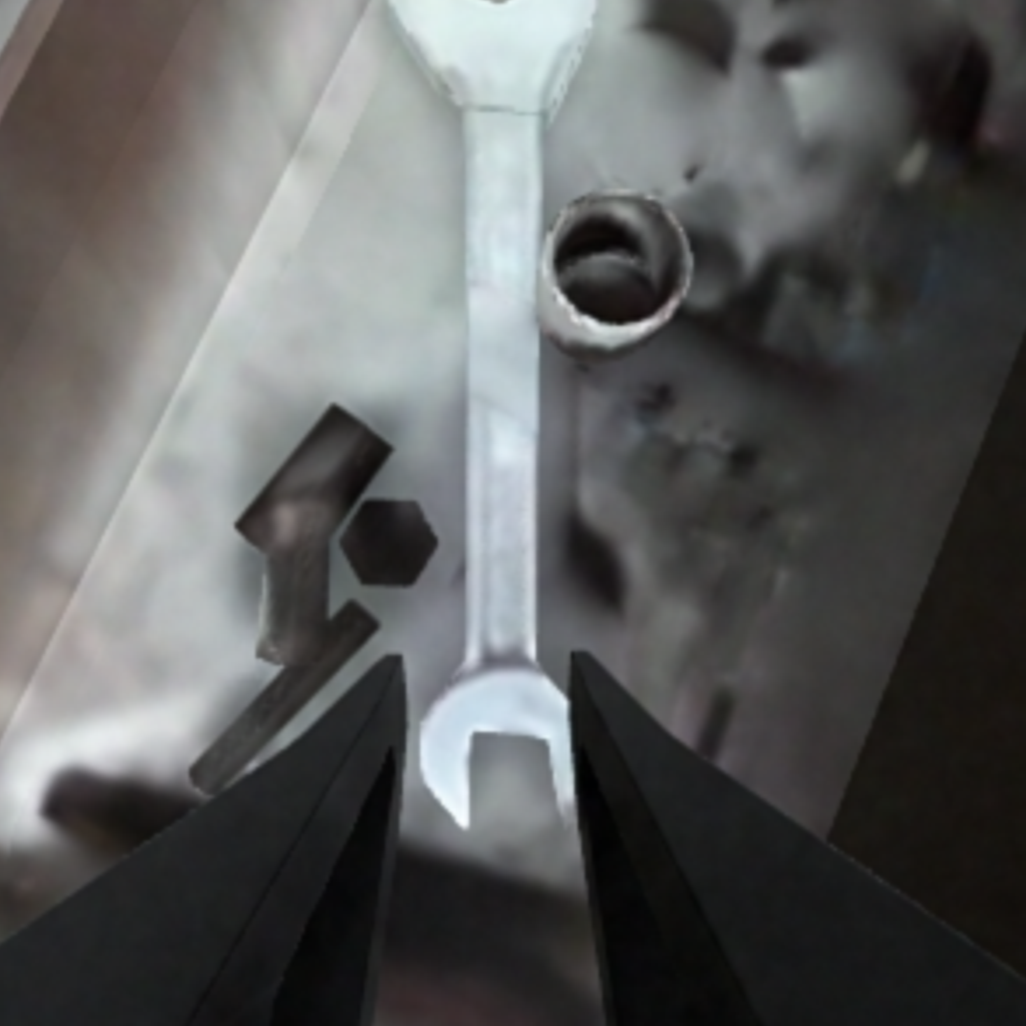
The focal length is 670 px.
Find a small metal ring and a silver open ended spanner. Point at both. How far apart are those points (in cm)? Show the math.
Small metal ring: at (604, 302), depth ~ 13.4 cm
Silver open ended spanner: at (491, 96), depth ~ 13.3 cm
Gap in the image plane ~ 4.6 cm
Depth gap = 13.4 - 13.3 = 0.1 cm
Straight-line distance = sqrt(gap in the image plane**2 + depth gap**2) = sqrt(4.6**2 + 0.1**2) = 4.6 cm
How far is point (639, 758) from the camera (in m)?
0.071
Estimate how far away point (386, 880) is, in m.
0.095
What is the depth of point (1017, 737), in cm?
10.0
